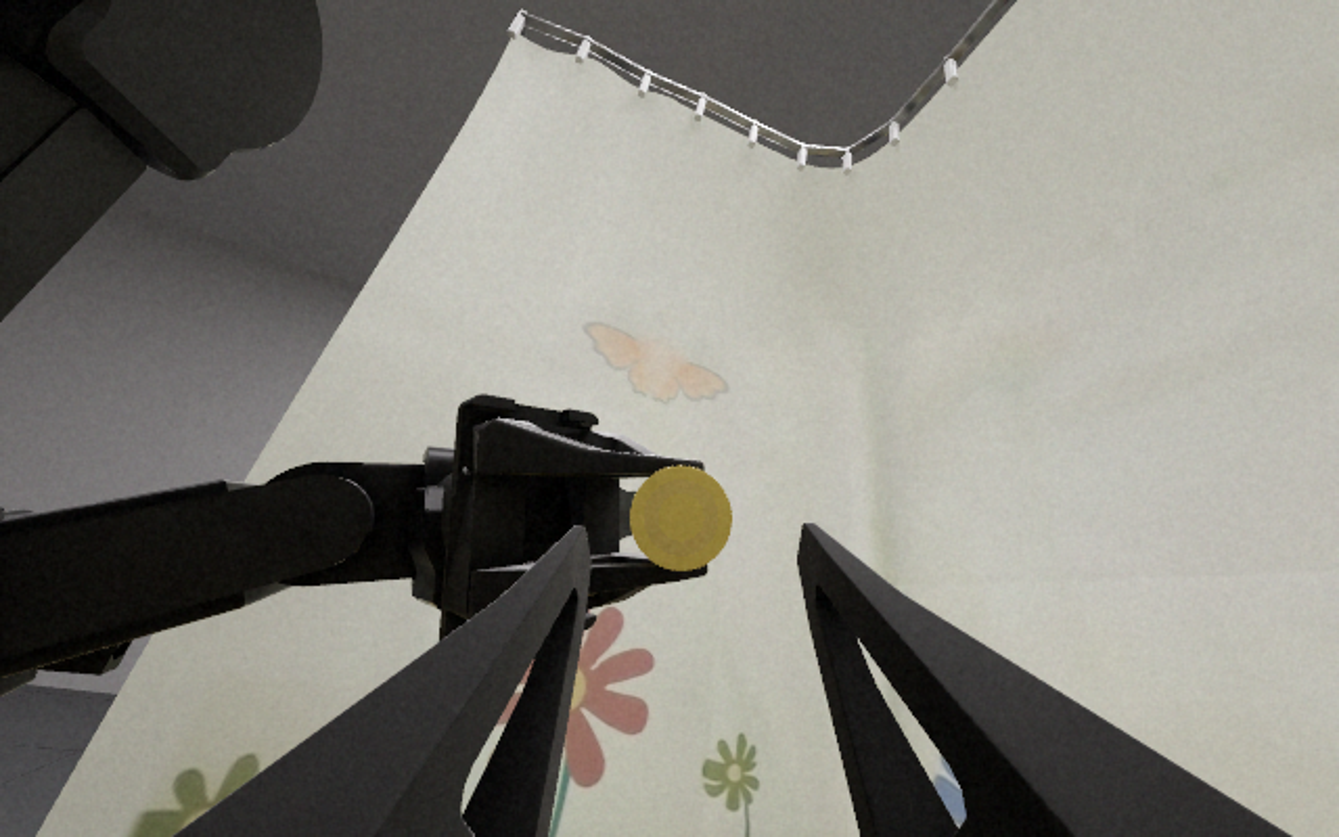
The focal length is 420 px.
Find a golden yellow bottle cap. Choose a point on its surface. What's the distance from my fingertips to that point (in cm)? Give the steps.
Where the fingertips would meet: pixel (693, 544), depth ≈ 11.0 cm
Golden yellow bottle cap: pixel (681, 501), depth ≈ 11.9 cm
Ahead = object depth - fingertip depth = 11.9 - 11.0 = 0.9 cm
Right of the fingertips ≈ -0.3 cm
Down from the fingertips ≈ -0.9 cm
Straight-line distance = sqrt(ahead^2 + right^2 + down^2) = sqrt(0.9^2 + (-0.3)^2 + (-0.9)^2) = 1.3 cm
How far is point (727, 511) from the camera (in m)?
0.118
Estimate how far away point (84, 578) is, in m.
0.159
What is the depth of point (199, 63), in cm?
20.6
